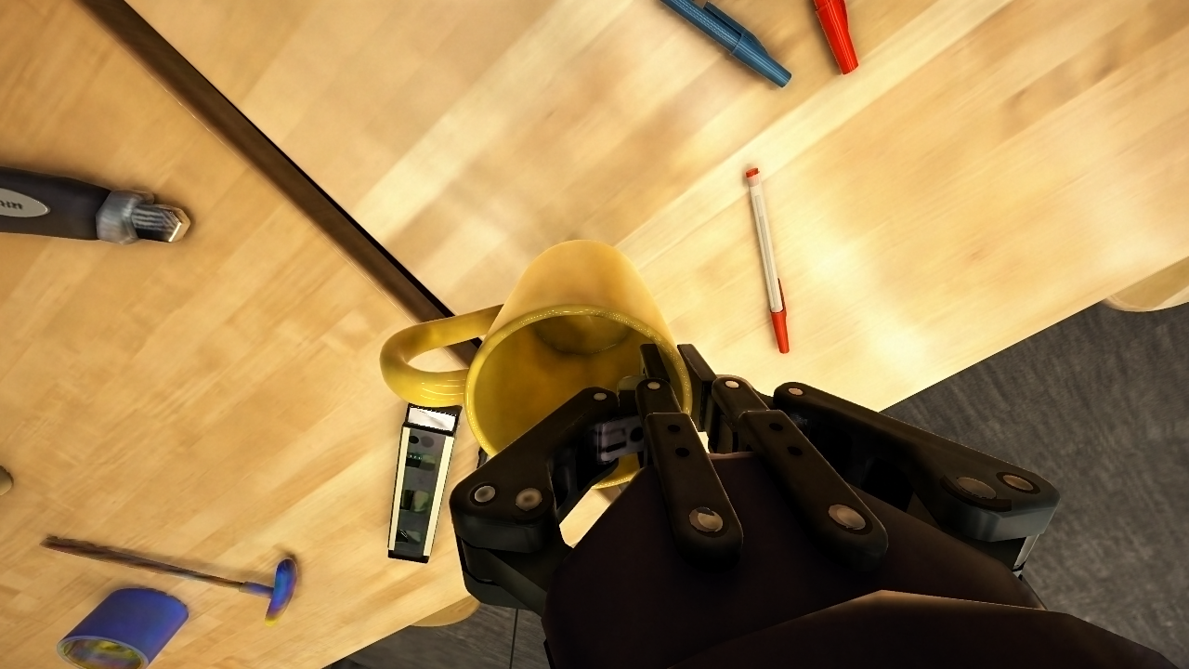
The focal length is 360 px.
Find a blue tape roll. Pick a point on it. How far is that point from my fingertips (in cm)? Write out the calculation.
Where the fingertips would meet: at (666, 365), depth ≈ 16.6 cm
Blue tape roll: at (138, 623), depth ≈ 41.4 cm
Ahead = object depth - fingertip depth = 41.4 - 16.6 = 24.8 cm
Right of the fingertips ≈ -55.4 cm
Down from the fingertips ≈ 31.6 cm
Total distance = √(ahead² + right² + down²) = √(24.8² + (-55.4)² + 31.6²) = 68.4 cm
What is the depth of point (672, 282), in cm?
28.1
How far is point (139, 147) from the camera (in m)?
0.229
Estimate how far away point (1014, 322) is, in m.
0.307
